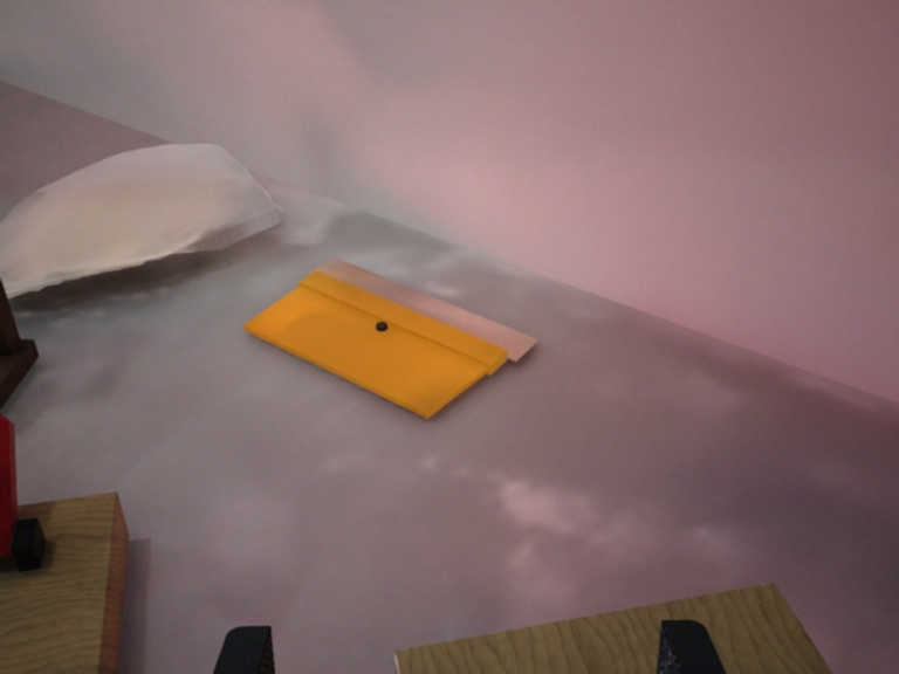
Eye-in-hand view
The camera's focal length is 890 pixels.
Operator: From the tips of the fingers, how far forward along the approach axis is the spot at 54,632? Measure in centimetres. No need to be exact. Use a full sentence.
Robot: The remaining forward travel before the fingers are even with the spot at 54,632 is 20 cm.
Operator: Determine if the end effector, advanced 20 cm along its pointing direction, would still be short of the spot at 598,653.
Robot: no
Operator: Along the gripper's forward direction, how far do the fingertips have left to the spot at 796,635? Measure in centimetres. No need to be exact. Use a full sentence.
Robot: In the pointing direction, the distance still to close between the jaws and the spot at 796,635 is 11 cm.
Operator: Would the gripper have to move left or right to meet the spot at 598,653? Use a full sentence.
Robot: Compared with the jaws, the spot at 598,653 is off to the right.
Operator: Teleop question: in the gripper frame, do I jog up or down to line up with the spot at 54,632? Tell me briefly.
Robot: You'd move down.
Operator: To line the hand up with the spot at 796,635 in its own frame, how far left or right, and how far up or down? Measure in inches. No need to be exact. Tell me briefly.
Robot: Go 4 in to the right and 3 in down.
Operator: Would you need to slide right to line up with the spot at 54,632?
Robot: no
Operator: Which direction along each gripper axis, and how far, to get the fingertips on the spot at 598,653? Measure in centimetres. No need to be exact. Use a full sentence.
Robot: You'd move 5 cm to the right, 8 cm down and 10 cm forward.
